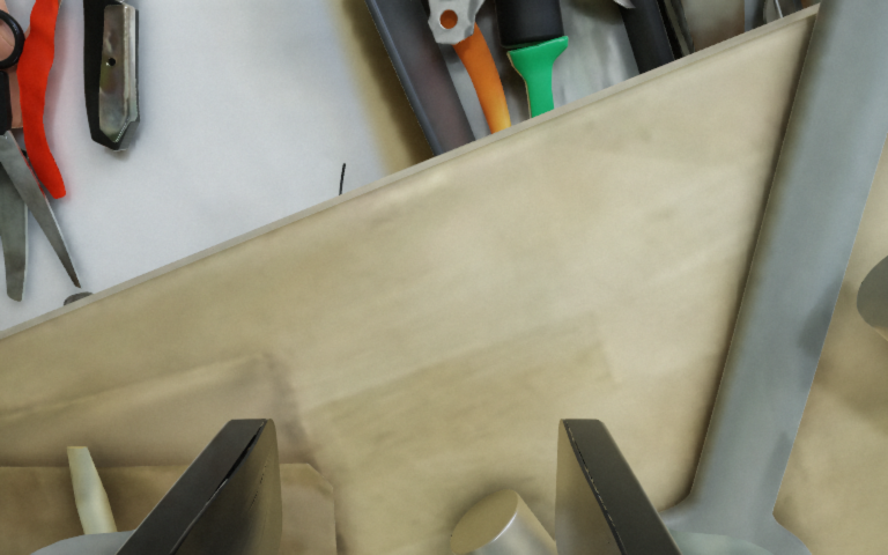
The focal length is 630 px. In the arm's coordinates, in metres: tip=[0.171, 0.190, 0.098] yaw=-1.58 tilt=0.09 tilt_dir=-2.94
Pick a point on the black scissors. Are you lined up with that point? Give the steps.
Black scissors: pixel (43, 214)
Where the gripper would land: (423, 339)
Error right in the picture: about -0.198 m
Error up in the picture: about -0.001 m
Picture right, in the arm's axes = (cos(yaw), sin(yaw)) = (cos(-1.58), sin(-1.58)) = (-0.009, -1.000)
Picture up, in the arm's axes = (-sin(yaw), cos(yaw)) = (1.000, -0.009)
Move = error right * picture right + error up * picture up = -0.198 * (-0.009, -1.000) + (-0.001) * (1.000, -0.009) = (0.001, 0.198) m
New position = tip + move = (0.171, 0.190) + (0.001, 0.198) = (0.172, 0.388) m
Length of the move = sqrt(0.001^2 + 0.198^2) = 0.198 m
Lined up (within 0.02 m)? 0.198 >= 0.02, so no
